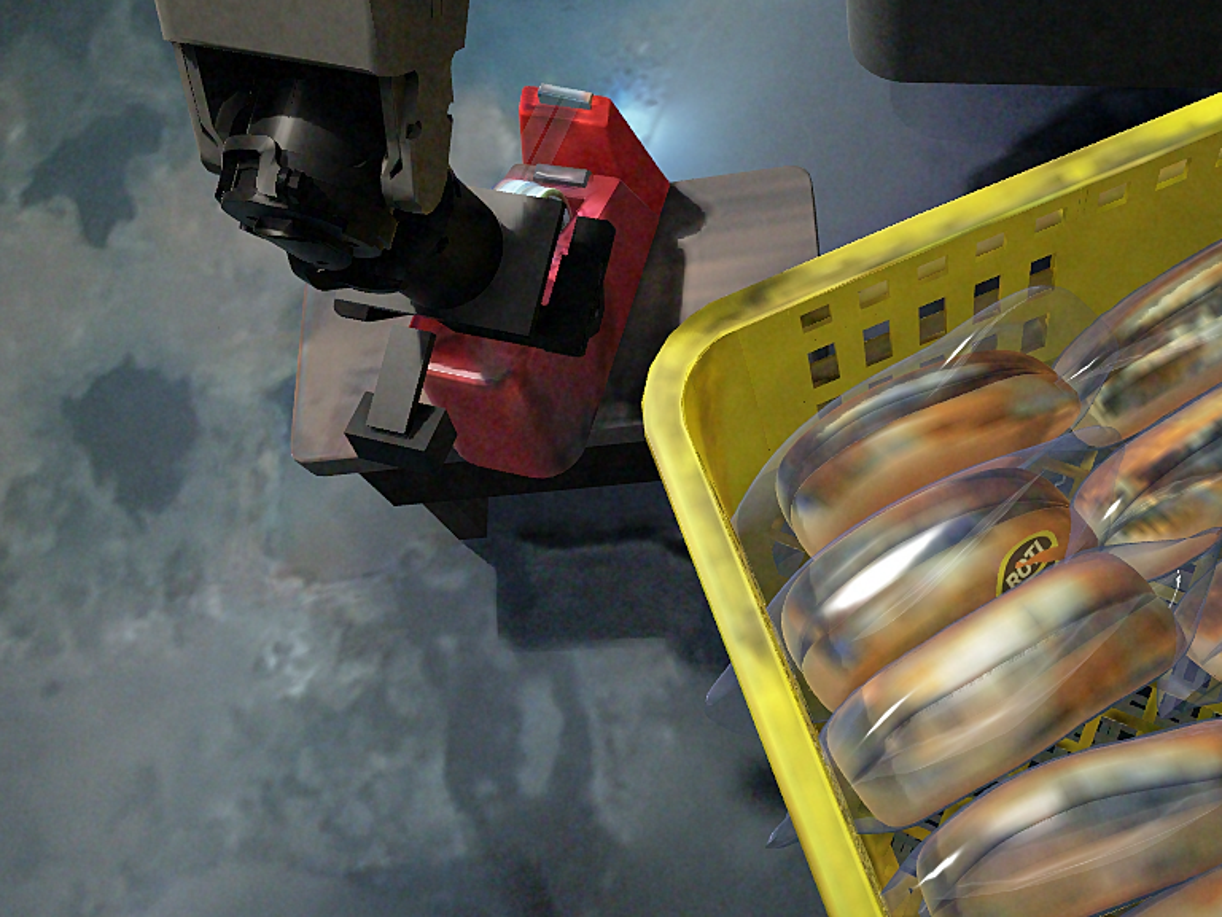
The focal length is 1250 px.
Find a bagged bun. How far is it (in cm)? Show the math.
Location: (1030, 682)
Edge pixels: (990, 600), (1070, 733)
Span in pixels = sqrt((1070 - 990)**2 + (733 - 600)**2) = 155 px
Real span ~ 5.8 cm
Depth = focal length * real span / span in pixels = 1250 * 5.8 / 155 = 46.8 cm
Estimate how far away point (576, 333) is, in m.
0.587
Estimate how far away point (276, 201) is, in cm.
44.5
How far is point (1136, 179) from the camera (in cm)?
49.7
